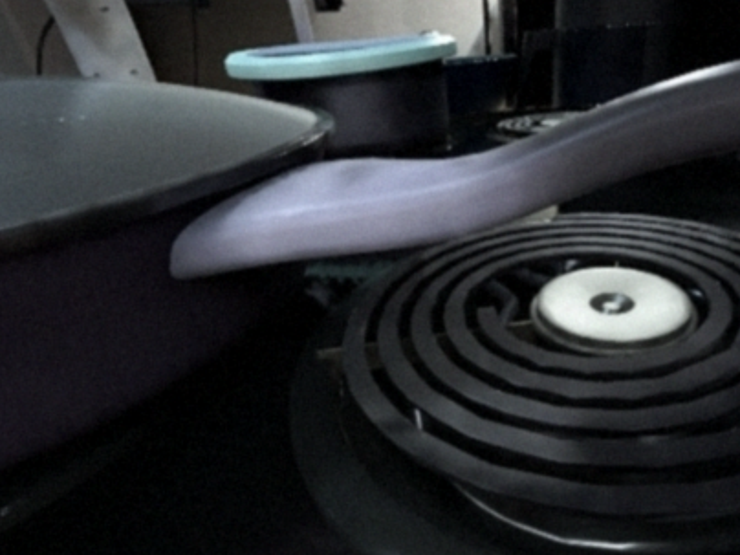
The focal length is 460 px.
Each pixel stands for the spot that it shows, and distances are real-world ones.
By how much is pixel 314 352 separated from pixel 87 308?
0.07 m

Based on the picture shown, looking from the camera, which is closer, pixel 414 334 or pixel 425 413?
pixel 425 413

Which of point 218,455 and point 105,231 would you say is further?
point 218,455

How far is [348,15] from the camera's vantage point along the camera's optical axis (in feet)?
4.96

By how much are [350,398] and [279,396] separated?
0.078 feet

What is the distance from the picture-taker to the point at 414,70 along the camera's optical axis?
17.70 inches

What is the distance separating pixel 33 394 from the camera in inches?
5.05

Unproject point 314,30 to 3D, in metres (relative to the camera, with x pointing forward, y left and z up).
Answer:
(1.563, 0.115, 0.722)

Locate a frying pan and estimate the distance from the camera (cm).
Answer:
[21,325], 11.8 cm

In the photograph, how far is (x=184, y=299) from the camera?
0.14 metres

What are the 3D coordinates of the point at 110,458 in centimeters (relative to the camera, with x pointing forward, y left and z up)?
(15.8, 7.1, -5.6)

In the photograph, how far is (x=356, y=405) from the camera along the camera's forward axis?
0.16 m

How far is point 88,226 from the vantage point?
0.11 metres

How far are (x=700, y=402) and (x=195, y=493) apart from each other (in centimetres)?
13.9

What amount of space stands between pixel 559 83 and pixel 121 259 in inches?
29.33

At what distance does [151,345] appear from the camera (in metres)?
0.14

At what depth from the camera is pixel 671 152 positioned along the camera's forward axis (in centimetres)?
8.3
